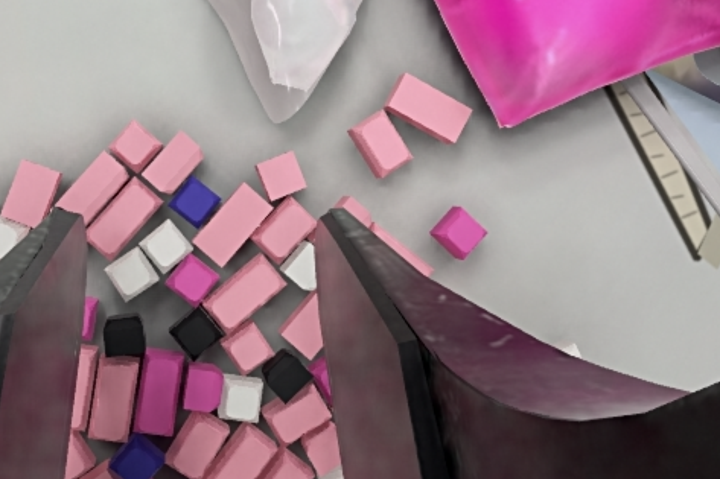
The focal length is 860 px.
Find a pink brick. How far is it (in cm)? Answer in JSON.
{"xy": [241, 342], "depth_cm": 17.7}
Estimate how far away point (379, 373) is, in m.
0.10
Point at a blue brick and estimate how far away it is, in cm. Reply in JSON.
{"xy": [189, 198], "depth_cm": 17.8}
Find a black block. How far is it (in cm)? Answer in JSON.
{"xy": [187, 327], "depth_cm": 17.7}
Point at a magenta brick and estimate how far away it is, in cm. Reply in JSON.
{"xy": [159, 393], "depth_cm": 17.5}
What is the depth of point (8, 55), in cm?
18.4
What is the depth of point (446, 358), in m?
0.09
